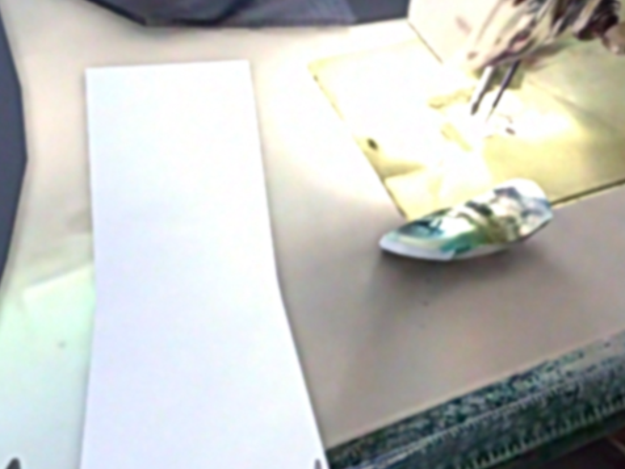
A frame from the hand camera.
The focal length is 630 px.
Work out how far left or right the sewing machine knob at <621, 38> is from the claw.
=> Estimate: 21.8 centimeters right.
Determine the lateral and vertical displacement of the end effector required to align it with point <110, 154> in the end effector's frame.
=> Go 7.1 centimeters left and 2.4 centimeters down.
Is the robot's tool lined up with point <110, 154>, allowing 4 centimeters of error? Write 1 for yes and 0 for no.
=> 0
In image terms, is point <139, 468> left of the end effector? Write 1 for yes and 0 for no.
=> 1
